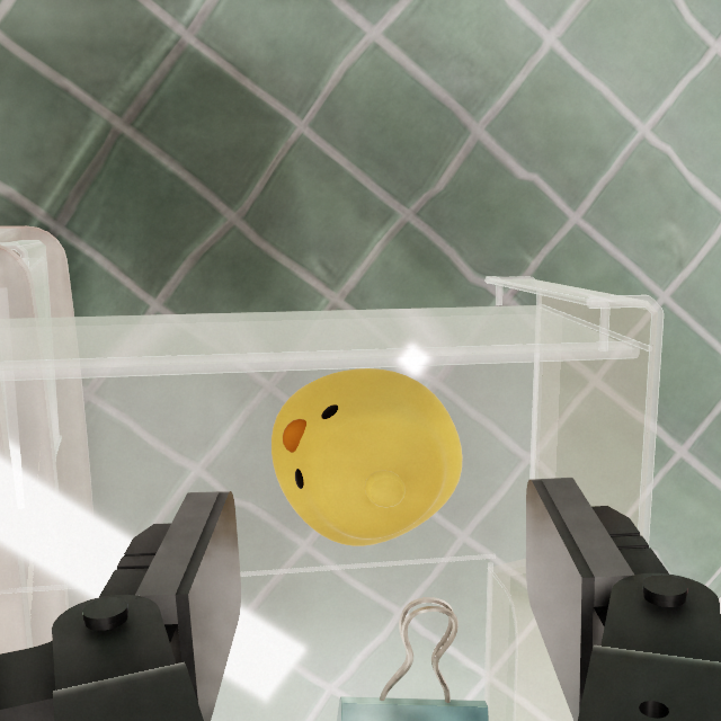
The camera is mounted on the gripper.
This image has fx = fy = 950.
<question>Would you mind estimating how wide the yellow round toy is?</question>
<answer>around 0.037 m</answer>
